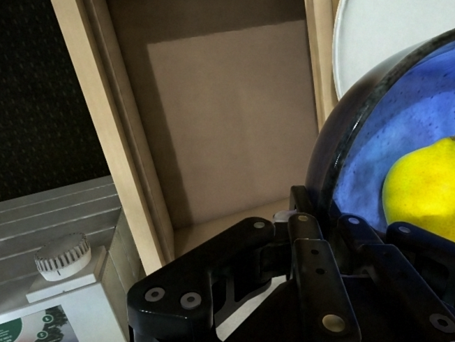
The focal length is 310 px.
(1) Give me the fingertip distance to the thermostat knob near 63,257. In centimetres, please.
Solution: 35.9 cm
